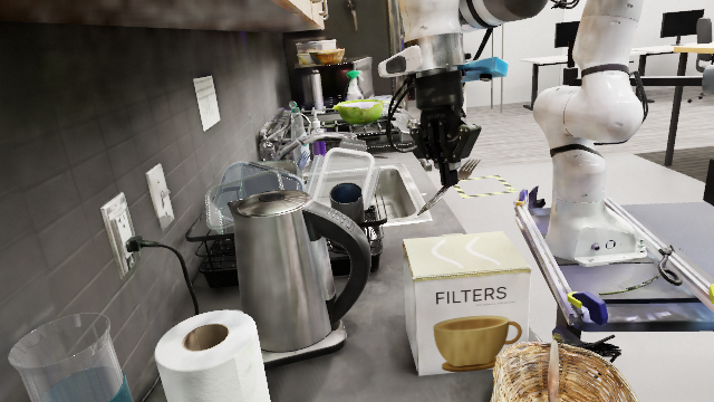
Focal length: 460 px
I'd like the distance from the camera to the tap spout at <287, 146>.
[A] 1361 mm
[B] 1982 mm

[A] 1361 mm

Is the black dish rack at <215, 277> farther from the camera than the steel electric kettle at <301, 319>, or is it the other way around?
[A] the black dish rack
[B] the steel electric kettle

[A] the black dish rack

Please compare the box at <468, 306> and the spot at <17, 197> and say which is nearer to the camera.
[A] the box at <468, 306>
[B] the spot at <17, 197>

[B] the spot at <17, 197>

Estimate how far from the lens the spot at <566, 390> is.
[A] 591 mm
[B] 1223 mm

[A] 591 mm

